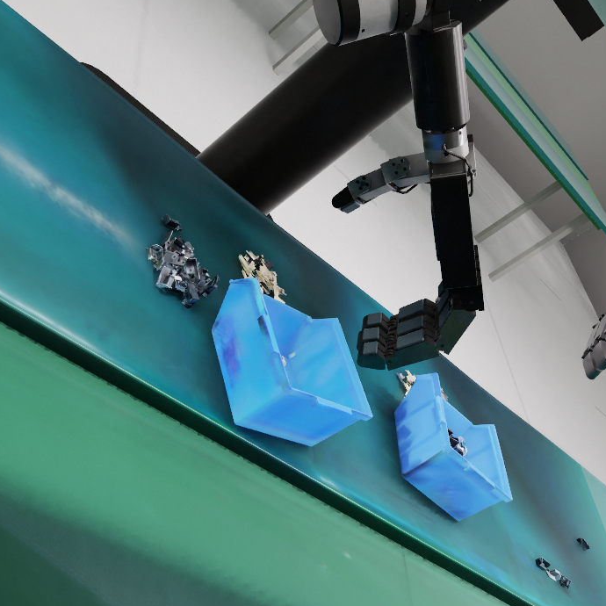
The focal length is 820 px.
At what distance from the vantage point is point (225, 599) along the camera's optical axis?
586mm

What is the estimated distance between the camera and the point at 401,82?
1.247 meters

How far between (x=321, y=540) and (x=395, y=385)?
0.313 m

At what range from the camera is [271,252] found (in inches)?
36.68

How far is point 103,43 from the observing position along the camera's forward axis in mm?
2591

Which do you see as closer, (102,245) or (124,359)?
(124,359)

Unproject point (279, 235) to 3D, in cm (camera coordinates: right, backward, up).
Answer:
(-2.8, -97.4, 8.0)

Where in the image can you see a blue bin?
[277, 393]

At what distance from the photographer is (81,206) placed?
69.2 cm

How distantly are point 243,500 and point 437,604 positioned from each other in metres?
0.275

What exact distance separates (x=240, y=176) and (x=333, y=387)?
2.185 ft

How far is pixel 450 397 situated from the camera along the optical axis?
111.9 centimetres

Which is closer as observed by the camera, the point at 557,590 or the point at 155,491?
the point at 155,491

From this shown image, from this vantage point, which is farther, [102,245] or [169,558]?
[102,245]

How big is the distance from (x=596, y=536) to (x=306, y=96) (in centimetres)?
83.0

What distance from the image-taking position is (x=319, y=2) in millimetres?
702

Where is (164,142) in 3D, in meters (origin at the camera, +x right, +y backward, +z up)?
(-0.148, -0.876, 0.172)

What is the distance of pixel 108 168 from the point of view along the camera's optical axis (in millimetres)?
760
